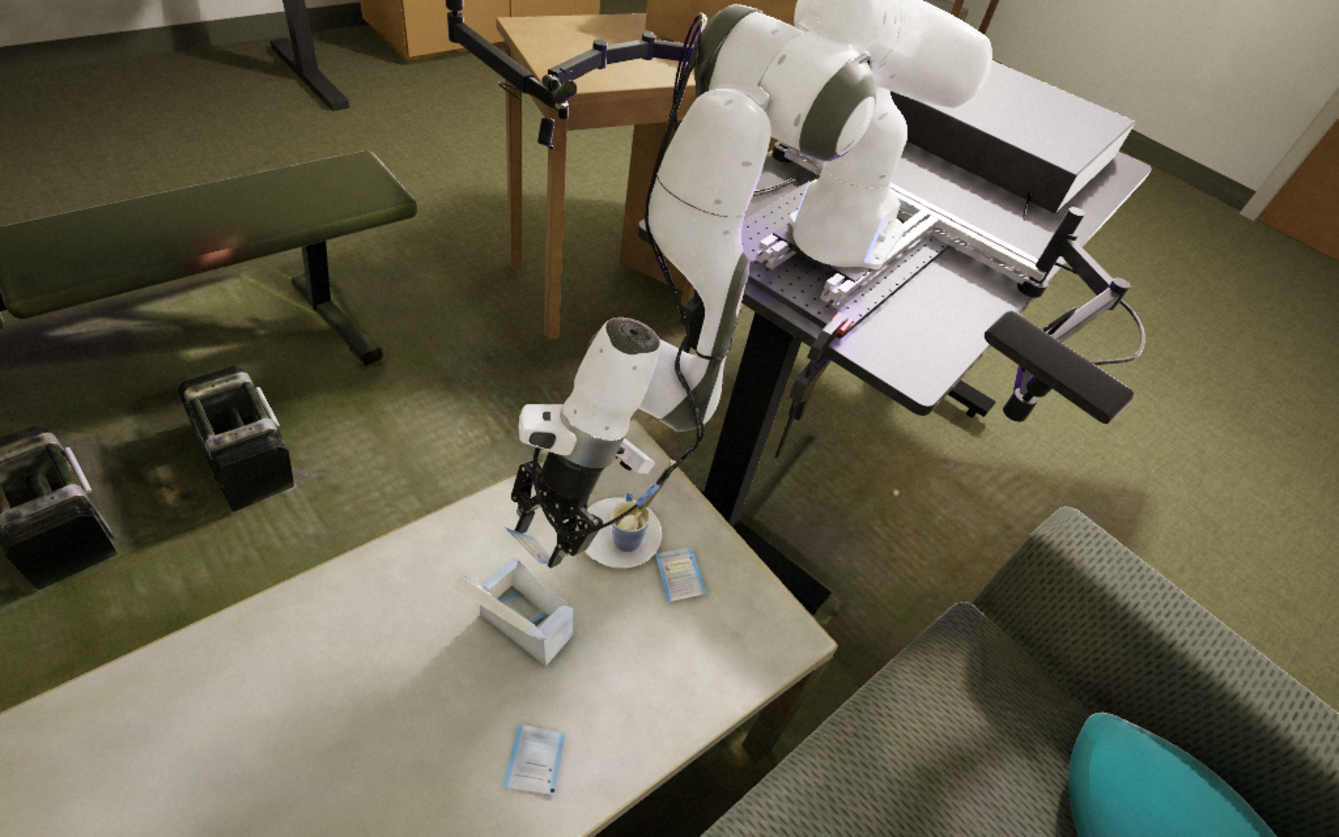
How broad is the tea sachet near (536, 753)?
[A] 0.068 meters
[B] 0.023 meters
[C] 0.040 meters

[A]

distance camera the tea sachet near (536, 753)
[A] 2.473 meters
[B] 1.034 meters
[C] 1.599 meters

[B]

